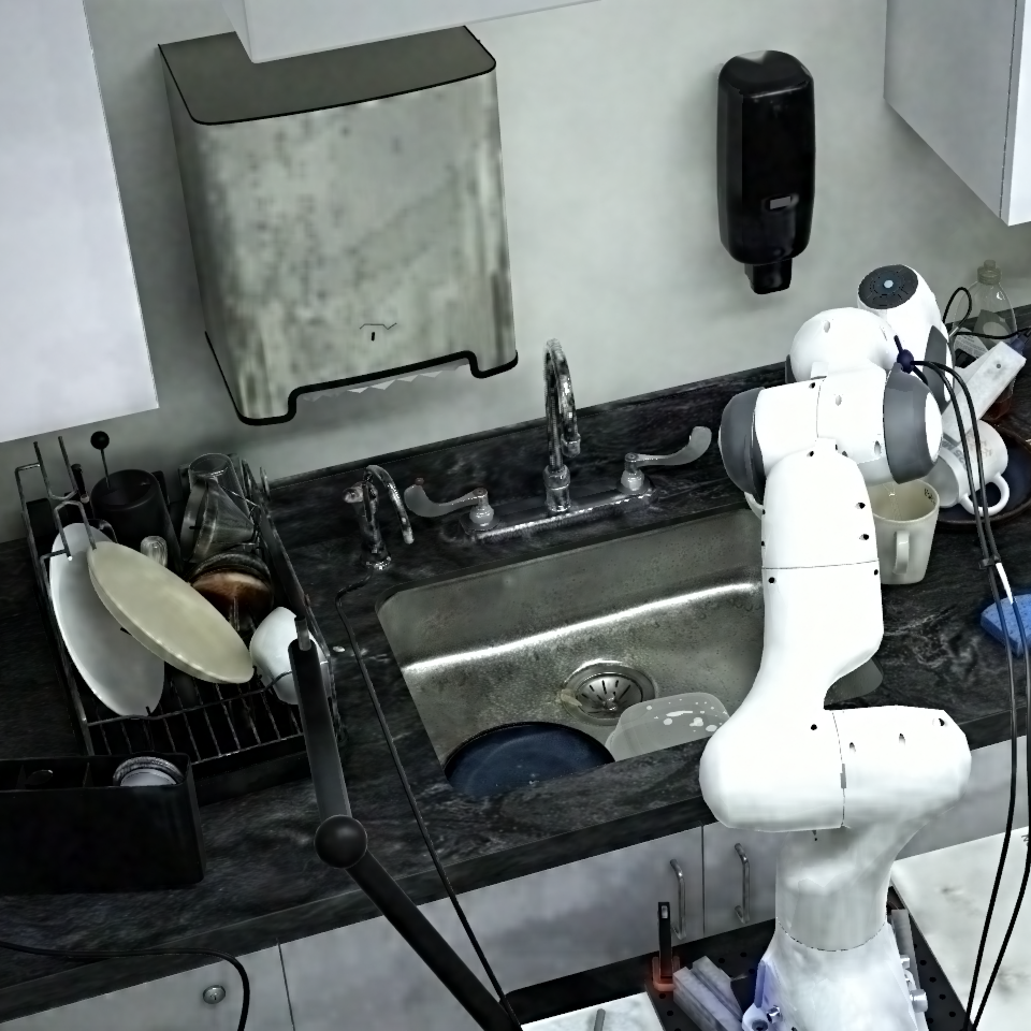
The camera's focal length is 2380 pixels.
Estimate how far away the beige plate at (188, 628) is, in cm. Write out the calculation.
Physical size ≈ 21.9 cm
Edge pixels: (87, 551), (248, 680)
Size in pixels = √((248 − 87)² + (680 − 551)²) = 206 px
Distance = focal length × physical size ÷ size in pixels = 2380 × 21.9 ÷ 206 = 253.0 cm
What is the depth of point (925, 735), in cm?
221.3
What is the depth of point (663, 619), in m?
3.067
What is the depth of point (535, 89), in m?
2.751
